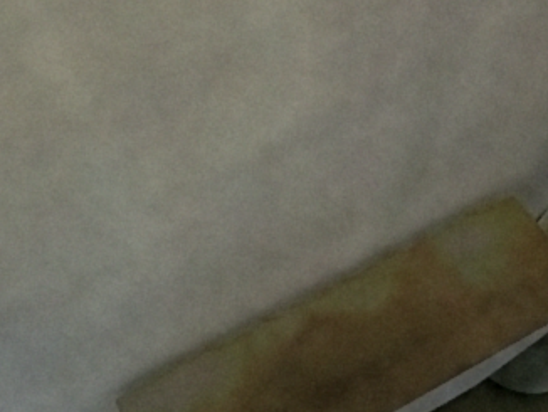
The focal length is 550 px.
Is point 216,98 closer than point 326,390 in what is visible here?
Yes

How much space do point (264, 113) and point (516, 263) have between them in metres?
0.227

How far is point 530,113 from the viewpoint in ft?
0.946

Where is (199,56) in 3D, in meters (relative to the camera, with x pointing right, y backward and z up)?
(-0.019, -0.146, 0.037)

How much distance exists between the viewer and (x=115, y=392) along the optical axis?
298 millimetres

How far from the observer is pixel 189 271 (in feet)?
0.760

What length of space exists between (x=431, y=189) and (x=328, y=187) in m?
0.087

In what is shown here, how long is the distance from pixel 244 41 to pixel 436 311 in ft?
0.735

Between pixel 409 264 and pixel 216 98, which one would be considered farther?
pixel 409 264

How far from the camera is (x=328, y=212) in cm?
25.8

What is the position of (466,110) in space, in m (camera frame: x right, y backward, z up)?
(0.082, -0.248, 0.039)

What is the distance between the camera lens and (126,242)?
19.2 centimetres

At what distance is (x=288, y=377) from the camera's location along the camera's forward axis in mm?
300

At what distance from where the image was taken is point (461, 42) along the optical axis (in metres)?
0.205

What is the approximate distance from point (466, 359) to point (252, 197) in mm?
173

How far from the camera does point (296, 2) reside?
0.491ft

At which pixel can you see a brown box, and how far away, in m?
(355, 372), 0.301 m
